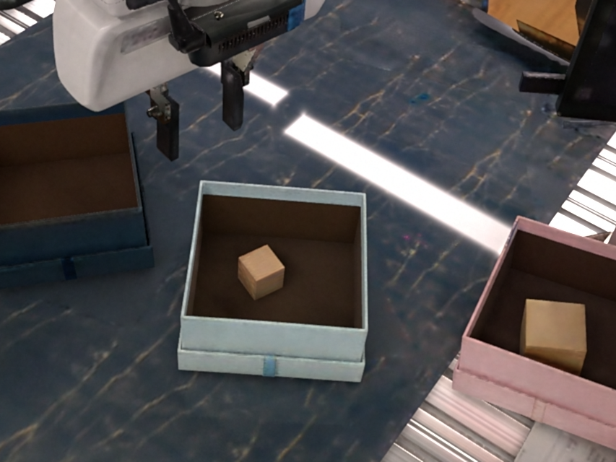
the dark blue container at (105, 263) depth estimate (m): 0.801
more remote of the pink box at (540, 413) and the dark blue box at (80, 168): dark blue box
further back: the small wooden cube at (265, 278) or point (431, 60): point (431, 60)
